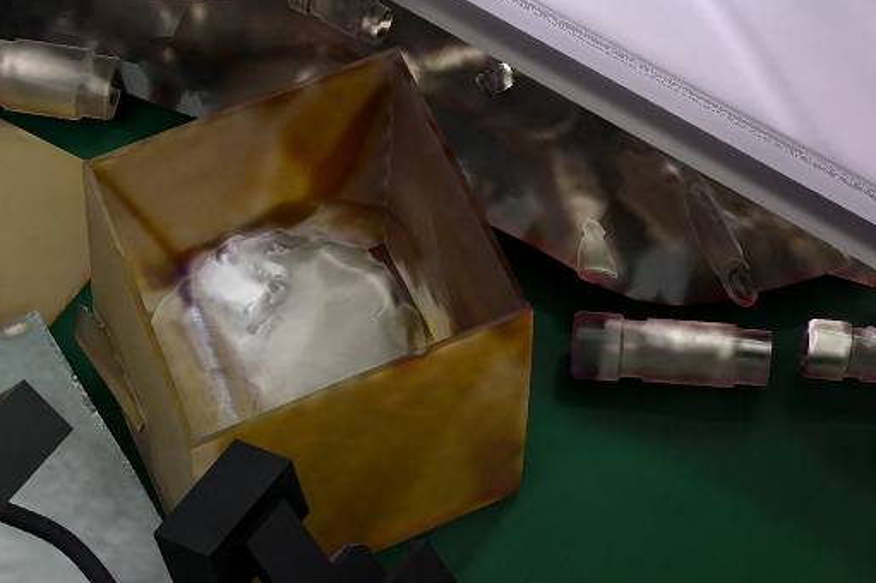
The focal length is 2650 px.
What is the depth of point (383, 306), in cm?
111.7
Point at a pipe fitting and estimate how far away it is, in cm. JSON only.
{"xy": [86, 78], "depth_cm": 125.5}
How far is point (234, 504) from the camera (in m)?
0.79
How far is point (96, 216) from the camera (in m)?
1.07
